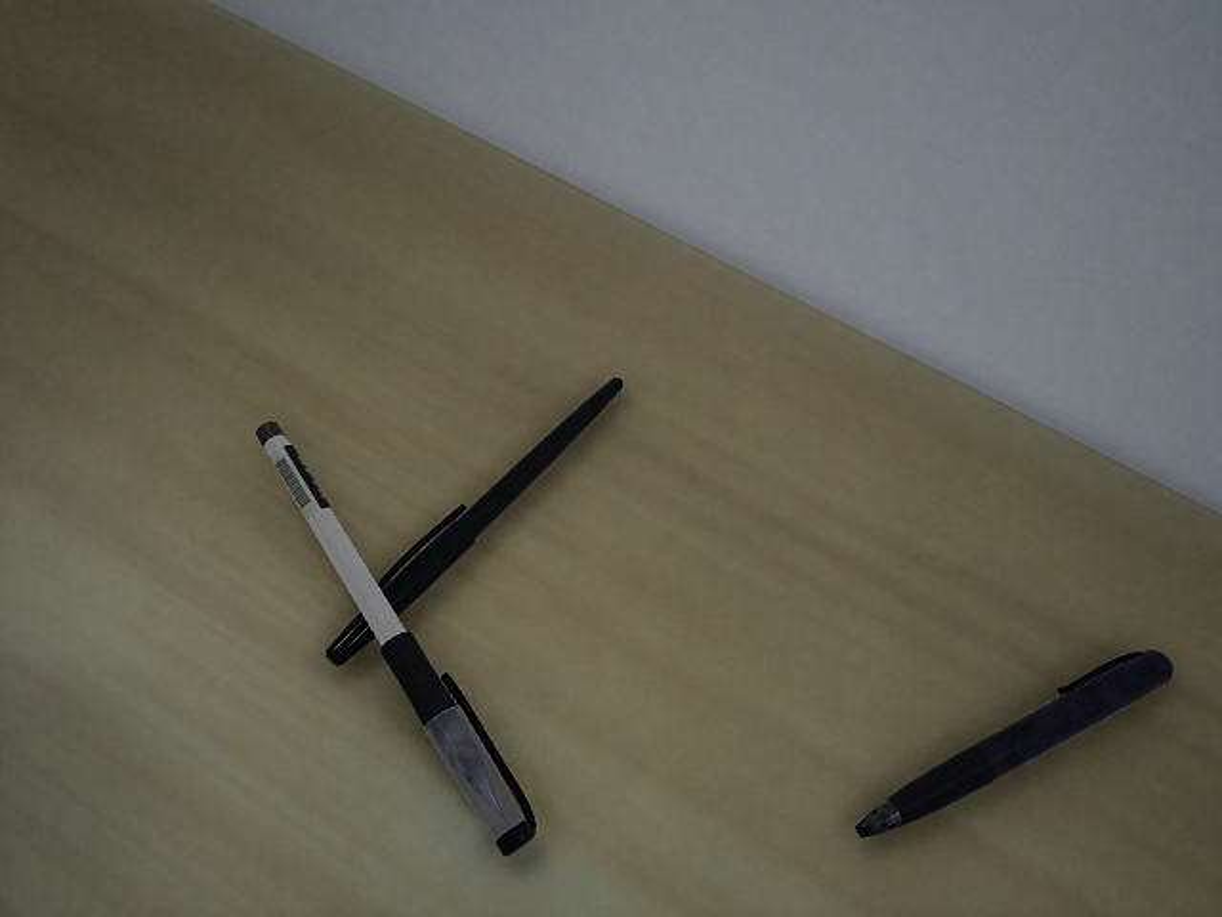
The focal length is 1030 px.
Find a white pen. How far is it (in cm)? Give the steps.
Pixel: (417, 675)
Edge pixels: (267, 422), (525, 846)
Size in the image = √((525 - 267)² + (846 - 422)²) = 496 px
Physical size ≈ 14.8 cm
Distance = focal length · physical size / size in the image = 1030 · 14.8 / 496 = 30.7 cm
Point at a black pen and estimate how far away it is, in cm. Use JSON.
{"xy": [480, 512], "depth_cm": 33.1}
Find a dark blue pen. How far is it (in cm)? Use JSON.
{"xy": [1091, 696], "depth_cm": 32.7}
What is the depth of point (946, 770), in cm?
30.2
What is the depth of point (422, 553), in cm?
31.7
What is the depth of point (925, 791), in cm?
29.7
